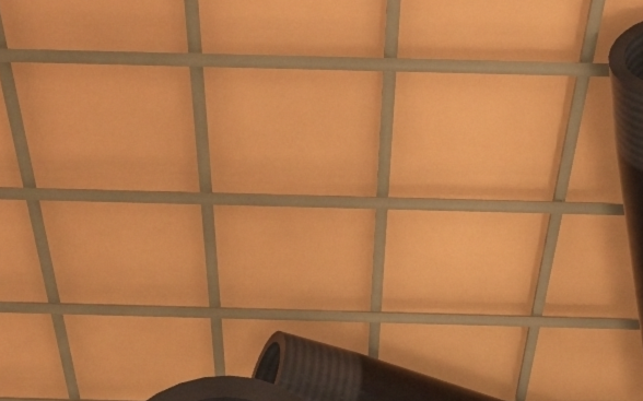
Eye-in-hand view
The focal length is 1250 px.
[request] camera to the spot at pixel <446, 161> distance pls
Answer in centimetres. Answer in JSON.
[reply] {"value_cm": 22.6}
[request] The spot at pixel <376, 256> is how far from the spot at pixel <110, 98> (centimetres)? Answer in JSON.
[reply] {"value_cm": 5.8}
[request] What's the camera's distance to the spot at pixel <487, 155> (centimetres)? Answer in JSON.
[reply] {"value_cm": 22.5}
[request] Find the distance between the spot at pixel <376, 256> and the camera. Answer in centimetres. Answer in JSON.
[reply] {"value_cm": 23.8}
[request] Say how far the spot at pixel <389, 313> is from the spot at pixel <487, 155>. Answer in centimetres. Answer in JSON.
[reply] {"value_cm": 4.1}
